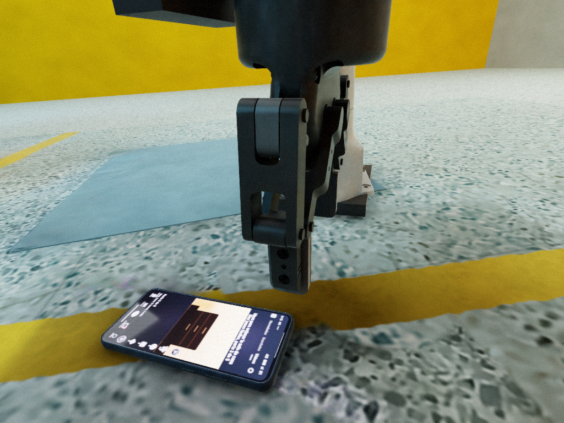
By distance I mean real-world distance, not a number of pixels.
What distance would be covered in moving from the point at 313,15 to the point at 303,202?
7.3cm

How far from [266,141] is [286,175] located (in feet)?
0.048

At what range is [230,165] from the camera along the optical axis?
0.771 metres

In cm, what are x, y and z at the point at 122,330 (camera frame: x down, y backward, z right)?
(11.2, -28.3, -14.9)

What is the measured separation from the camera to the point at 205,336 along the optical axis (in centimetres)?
27.1

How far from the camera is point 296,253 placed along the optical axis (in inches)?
5.80

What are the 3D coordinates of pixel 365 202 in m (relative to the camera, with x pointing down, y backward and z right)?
(-0.013, -0.470, 0.131)

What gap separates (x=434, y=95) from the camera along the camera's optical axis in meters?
1.828

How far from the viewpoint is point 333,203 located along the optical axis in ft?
0.783

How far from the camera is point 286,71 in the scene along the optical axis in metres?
0.129

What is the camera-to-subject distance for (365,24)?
0.124m

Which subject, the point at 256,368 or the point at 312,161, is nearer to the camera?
the point at 312,161

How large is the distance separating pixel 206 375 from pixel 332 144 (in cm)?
20.6

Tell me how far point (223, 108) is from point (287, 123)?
6.224 ft

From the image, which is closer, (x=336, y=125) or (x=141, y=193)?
(x=336, y=125)

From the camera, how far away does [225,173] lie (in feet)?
2.339

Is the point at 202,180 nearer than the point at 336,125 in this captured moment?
No
